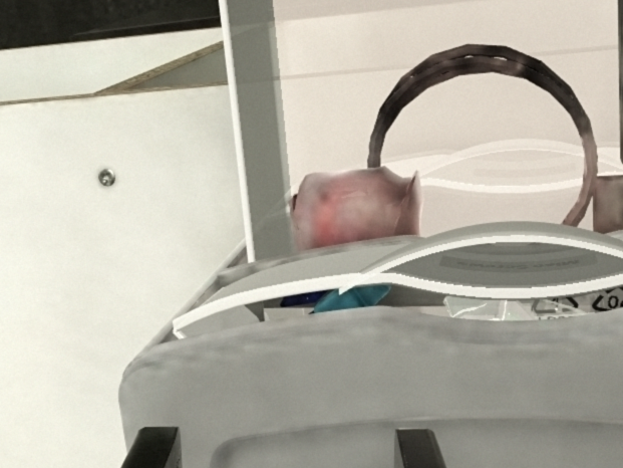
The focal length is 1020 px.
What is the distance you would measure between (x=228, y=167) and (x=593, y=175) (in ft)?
0.499

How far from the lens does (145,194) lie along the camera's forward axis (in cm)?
40.8

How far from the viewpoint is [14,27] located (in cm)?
124.6

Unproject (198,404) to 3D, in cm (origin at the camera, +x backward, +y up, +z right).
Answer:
(-23.0, -3.8, -2.6)

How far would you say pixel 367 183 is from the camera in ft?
0.949

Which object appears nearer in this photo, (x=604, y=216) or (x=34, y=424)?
(x=604, y=216)

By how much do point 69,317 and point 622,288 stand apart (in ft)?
0.840

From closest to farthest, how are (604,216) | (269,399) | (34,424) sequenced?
(269,399)
(604,216)
(34,424)

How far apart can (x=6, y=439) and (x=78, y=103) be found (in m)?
0.160

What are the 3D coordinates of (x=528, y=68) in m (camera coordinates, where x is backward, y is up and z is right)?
(-0.294, 0.048, 0.063)

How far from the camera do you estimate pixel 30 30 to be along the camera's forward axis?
4.079 ft

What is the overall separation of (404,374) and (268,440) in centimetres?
3.7

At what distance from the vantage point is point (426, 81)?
0.300 meters

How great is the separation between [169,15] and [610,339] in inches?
25.40

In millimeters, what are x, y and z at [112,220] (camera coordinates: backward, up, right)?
(-414, 6, -81)

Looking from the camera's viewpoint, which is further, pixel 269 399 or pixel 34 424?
pixel 34 424

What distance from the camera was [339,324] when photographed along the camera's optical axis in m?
0.219

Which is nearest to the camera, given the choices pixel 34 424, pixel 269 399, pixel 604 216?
pixel 269 399

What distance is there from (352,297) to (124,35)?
0.501 m

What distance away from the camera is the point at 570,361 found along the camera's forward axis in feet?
0.685

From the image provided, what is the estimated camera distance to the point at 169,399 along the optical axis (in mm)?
231

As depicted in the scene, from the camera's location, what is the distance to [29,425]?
45.2 cm
